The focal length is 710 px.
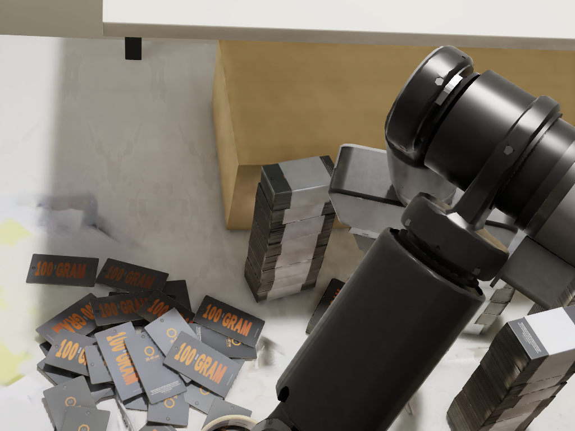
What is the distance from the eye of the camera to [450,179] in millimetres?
368

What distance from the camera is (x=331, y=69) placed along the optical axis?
1.141m

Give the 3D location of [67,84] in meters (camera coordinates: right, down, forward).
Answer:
(-0.385, -0.229, 1.237)

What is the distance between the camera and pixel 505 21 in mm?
712

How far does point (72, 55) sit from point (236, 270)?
1.835ft

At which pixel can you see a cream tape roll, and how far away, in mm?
(227, 420), 842 mm

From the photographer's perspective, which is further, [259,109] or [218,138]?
[218,138]

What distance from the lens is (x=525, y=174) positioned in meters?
0.337

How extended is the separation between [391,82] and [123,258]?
0.505 m

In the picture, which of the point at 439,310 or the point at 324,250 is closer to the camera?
the point at 439,310

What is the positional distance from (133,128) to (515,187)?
93.3cm

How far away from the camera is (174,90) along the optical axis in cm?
127.1

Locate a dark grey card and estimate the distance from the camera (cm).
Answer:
(211,376), 88.9 cm

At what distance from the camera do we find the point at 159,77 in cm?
128.8

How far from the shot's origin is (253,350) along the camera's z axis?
36.80 inches

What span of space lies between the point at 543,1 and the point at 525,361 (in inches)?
15.00

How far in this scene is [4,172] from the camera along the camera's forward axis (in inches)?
42.52

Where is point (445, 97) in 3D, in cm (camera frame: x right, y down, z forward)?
(7.8, -5.8, 34.9)

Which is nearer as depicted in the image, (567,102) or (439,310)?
(439,310)
